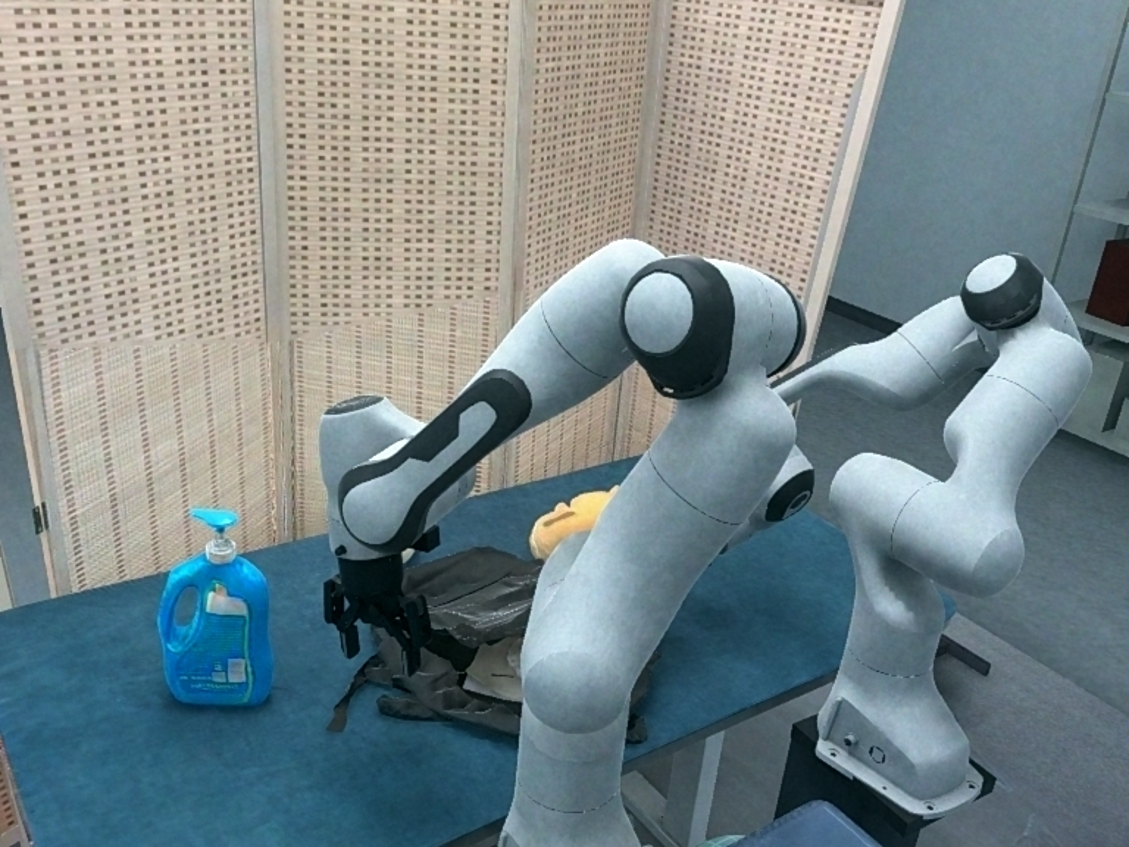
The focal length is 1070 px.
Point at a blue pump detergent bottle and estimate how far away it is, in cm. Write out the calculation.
Pixel: (235, 622)
Edges: (160, 633), (267, 626)
Size in pixels = √((267 − 160)² + (633 − 626)²) = 107 px
Physical size ≈ 13.3 cm
Depth = focal length × physical size ÷ size in pixels = 1070 × 13.3 ÷ 107 = 133.0 cm
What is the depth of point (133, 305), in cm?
161.1
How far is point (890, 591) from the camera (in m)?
1.333
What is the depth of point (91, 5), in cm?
142.4
